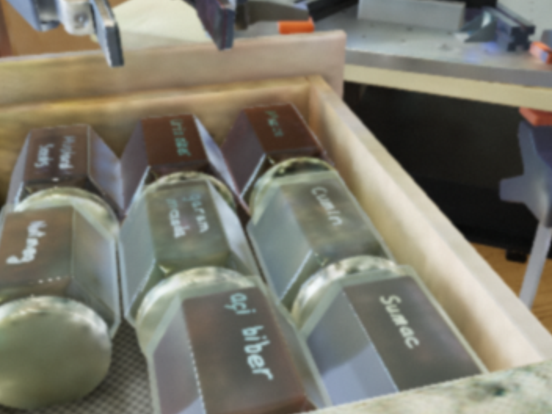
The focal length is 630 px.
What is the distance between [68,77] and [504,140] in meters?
0.951

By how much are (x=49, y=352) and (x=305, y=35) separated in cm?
30.5

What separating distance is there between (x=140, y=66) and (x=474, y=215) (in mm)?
780

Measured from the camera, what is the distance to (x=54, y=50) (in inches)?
62.65

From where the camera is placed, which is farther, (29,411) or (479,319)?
(29,411)

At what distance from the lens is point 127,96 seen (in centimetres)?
46.5

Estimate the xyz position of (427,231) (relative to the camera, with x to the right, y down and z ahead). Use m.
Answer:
(0.079, 0.013, 0.329)

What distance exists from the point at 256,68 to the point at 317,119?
6.2cm

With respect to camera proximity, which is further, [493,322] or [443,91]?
[443,91]

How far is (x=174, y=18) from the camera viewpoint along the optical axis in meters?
0.721

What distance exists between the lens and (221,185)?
0.402m

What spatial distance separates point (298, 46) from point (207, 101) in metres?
0.083

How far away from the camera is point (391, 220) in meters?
0.373

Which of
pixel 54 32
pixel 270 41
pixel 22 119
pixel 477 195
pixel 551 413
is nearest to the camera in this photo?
pixel 551 413

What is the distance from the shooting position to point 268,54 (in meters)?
0.485

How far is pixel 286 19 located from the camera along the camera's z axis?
2.060ft

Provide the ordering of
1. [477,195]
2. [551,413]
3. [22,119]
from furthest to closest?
[477,195], [22,119], [551,413]

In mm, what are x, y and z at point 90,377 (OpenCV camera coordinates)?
(-93, 85, 316)

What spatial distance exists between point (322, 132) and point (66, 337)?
0.831 ft

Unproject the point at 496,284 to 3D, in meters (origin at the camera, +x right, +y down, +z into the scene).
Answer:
(0.100, 0.035, 0.285)

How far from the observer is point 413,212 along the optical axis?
0.342 m

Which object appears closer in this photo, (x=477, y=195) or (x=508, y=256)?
(x=477, y=195)

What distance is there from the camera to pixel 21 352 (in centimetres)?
29.7
